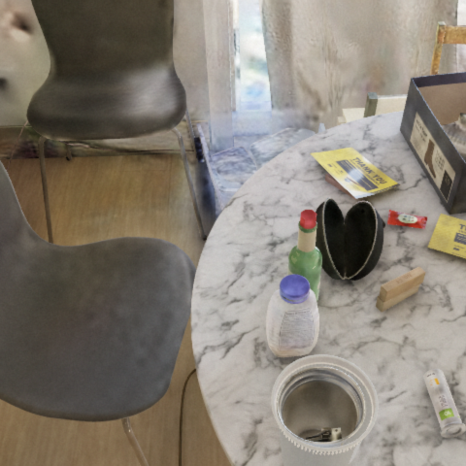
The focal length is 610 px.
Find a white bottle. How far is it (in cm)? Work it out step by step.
Position in the image: (298, 338)
Edges: (266, 323), (319, 323)
Apparent size = 319 - 266 = 53 px
Actual size ≈ 7.2 cm
Distance from the camera = focal length * actual size / apparent size = 610 * 7.2 / 53 = 82.9 cm
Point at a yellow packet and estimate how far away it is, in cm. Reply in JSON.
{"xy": [380, 183], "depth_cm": 112.9}
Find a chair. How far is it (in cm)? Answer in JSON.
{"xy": [53, 364], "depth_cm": 120.7}
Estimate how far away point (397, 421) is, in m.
0.803
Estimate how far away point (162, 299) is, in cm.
131.6
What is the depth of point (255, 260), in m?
1.001
